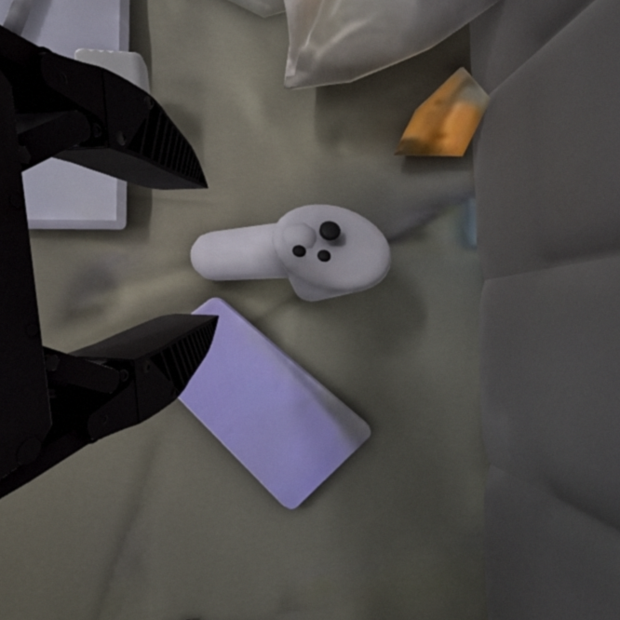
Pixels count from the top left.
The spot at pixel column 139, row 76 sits 0.234 meters from the camera.
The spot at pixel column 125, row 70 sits 0.231 meters from the camera.
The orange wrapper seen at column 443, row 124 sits 0.291 meters from the camera.
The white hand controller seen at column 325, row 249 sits 0.228 meters from the camera.
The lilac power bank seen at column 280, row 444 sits 0.270 meters from the camera.
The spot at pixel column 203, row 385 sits 0.260 meters from the camera.
